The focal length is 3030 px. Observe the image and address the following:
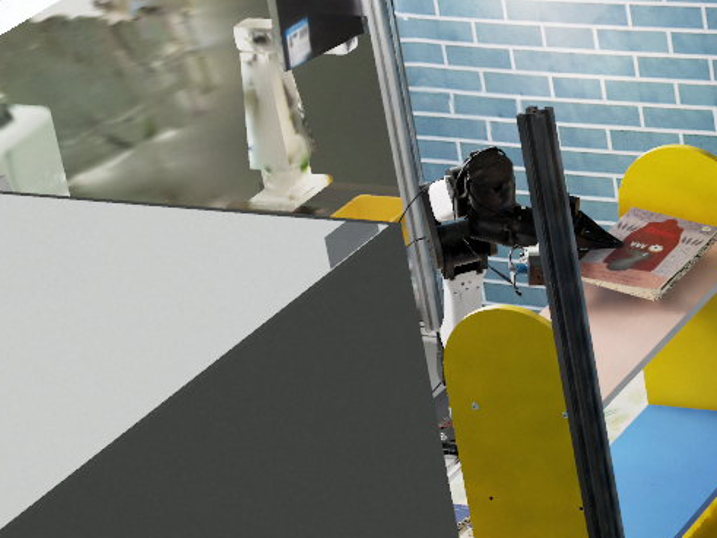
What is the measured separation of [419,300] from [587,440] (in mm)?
1675

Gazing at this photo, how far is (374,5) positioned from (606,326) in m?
1.03

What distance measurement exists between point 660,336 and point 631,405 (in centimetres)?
76.6

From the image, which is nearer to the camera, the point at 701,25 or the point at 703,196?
the point at 703,196

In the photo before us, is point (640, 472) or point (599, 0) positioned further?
point (599, 0)

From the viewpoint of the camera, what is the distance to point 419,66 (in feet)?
15.74

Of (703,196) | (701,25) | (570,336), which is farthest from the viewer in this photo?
(701,25)

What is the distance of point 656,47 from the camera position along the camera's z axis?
4.53 meters

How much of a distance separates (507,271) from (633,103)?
1.355 ft

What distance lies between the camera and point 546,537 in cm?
379.8

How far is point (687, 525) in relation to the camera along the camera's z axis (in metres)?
3.93

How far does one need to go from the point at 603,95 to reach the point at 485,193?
2.249ft

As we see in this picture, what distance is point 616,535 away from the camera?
11.021ft

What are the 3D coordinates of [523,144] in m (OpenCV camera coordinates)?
(0.173, -0.131, 3.170)

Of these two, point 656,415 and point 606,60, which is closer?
point 656,415

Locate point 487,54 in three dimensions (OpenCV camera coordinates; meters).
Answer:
(0.200, -0.332, 4.710)

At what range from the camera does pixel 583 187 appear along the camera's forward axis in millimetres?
4714

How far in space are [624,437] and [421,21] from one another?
88.8 centimetres

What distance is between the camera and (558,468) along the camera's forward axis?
3741mm

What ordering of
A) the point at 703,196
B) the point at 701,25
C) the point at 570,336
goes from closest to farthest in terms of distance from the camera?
the point at 570,336 → the point at 703,196 → the point at 701,25

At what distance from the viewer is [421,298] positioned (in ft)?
16.25

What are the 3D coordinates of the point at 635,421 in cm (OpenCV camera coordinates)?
(38.7, 21.3, 422.2)

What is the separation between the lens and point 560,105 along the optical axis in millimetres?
4672
